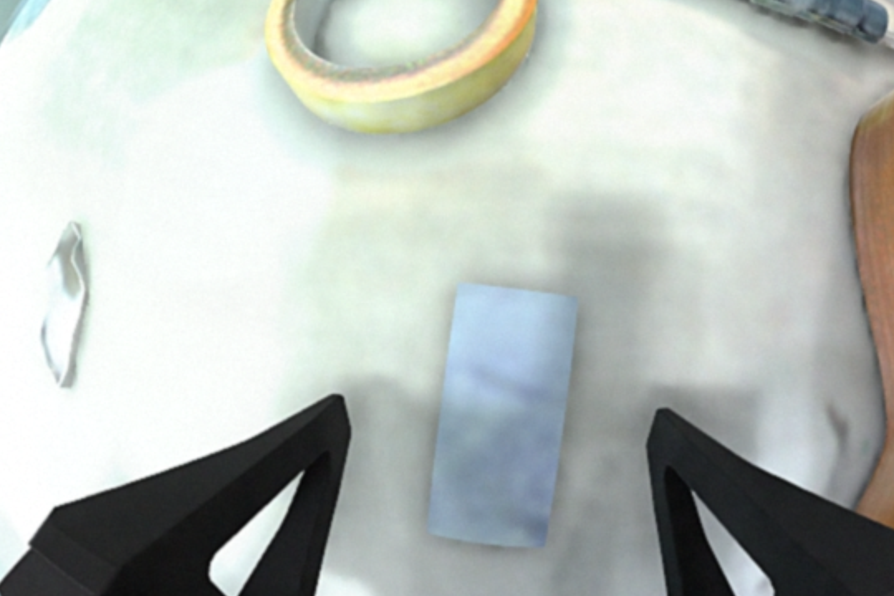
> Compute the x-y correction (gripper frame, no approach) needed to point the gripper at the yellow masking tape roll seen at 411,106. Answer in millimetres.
Left 27 millimetres, up 72 millimetres.
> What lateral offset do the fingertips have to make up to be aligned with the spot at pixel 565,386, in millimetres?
Right 18 millimetres.
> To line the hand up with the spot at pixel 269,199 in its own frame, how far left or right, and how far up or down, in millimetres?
Left 79 millimetres, up 45 millimetres.
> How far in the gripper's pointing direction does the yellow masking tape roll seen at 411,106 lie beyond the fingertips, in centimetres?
5.0 centimetres.
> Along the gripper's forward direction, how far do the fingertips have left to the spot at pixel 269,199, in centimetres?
4.9 centimetres.
